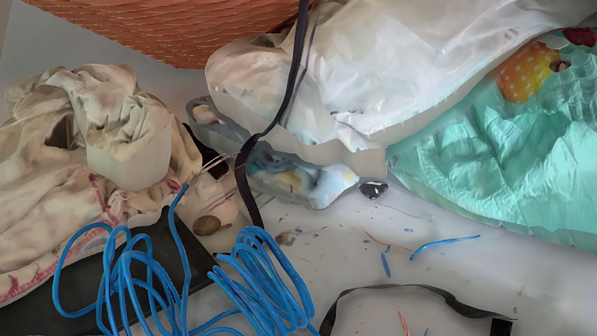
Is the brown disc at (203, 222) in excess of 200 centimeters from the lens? no
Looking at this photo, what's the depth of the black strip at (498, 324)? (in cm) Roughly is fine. 55 centimeters
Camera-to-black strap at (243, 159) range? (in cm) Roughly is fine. 66 centimeters
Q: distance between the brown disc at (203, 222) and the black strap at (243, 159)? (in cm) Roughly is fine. 6 centimeters
